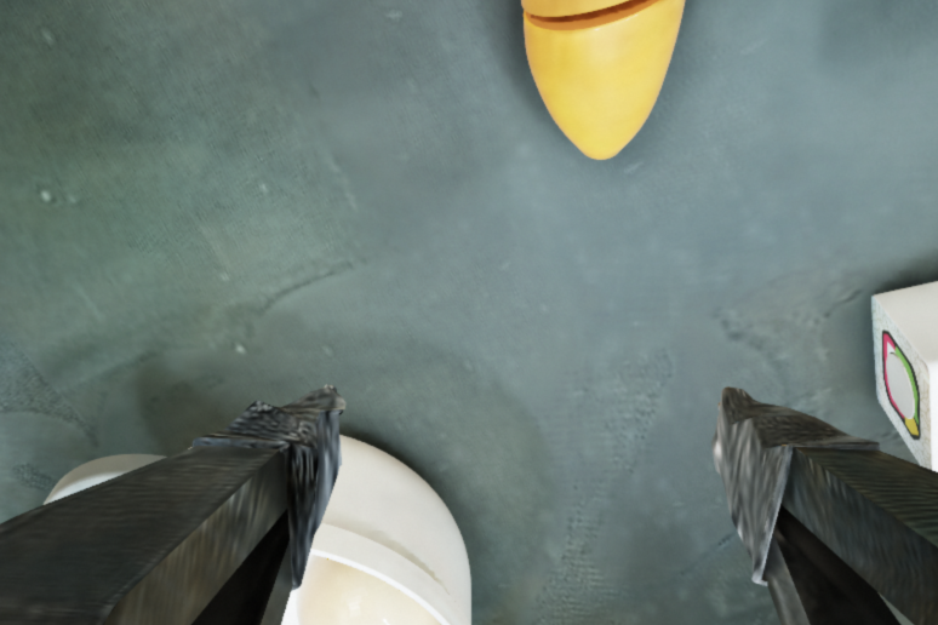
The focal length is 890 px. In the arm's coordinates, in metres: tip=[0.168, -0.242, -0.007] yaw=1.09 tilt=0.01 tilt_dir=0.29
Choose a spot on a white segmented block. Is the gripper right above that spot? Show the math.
White segmented block: pixel (937, 385)
Where the gripper would land: (516, 197)
Error right in the image: about 0.101 m
Error up in the image: about -0.031 m
Image right, in the arm's axes = (cos(yaw), sin(yaw)) = (cos(1.09), sin(1.09)) = (0.462, 0.887)
Image up, in the arm's axes = (-sin(yaw), cos(yaw)) = (-0.887, 0.462)
Move = error right * image right + error up * image up = 0.101 * (0.462, 0.887) + (-0.031) * (-0.887, 0.462) = (0.074, 0.075) m
Target = tip + move = (0.168, -0.242) + (0.074, 0.075) = (0.242, -0.167) m
Distance to move = sqrt(0.074^2 + 0.075^2) = 0.105 m
Lined up (within 0.02 m)? 0.105 >= 0.02, so no
